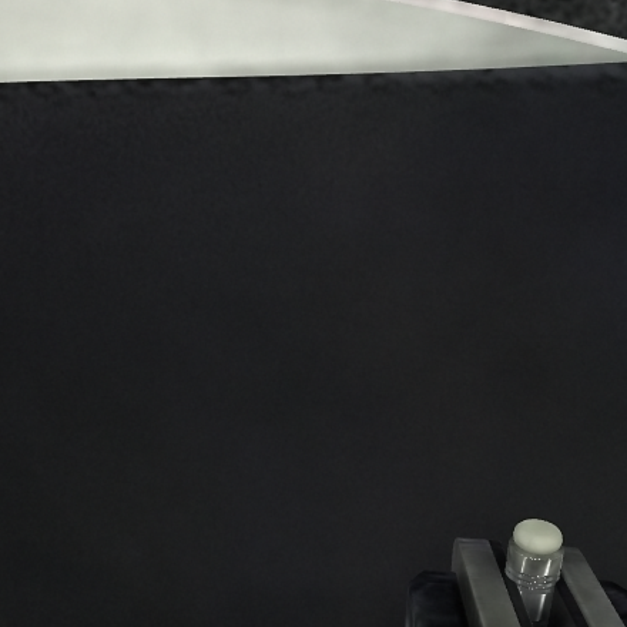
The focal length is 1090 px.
more remote of the spot at (147, 168) and the spot at (522, 539):
The spot at (147, 168).
nearest pick (the spot at (295, 77), the spot at (502, 552)):
The spot at (502, 552).
depth to the spot at (167, 567):
8 inches.
distance between the spot at (4, 106) and the spot at (295, 77):
2 inches.
the spot at (79, 476) distance from lens:
8 inches.
the spot at (4, 106) depth:
7 inches.
